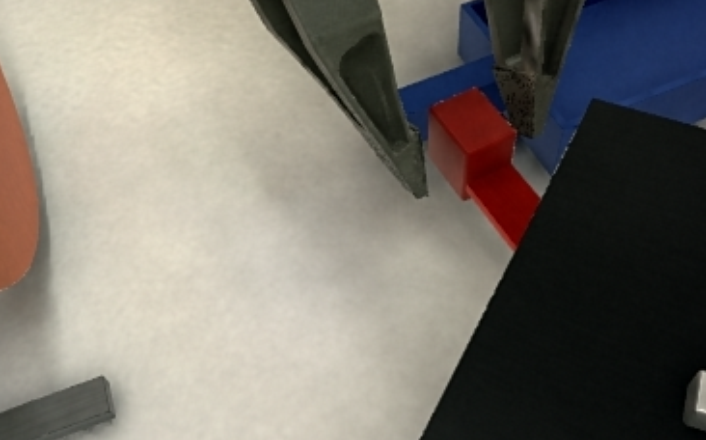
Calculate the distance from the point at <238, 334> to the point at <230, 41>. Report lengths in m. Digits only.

0.157

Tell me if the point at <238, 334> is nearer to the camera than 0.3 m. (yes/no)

yes

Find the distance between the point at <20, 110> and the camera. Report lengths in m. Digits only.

0.326

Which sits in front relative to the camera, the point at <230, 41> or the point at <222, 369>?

point at <222, 369>

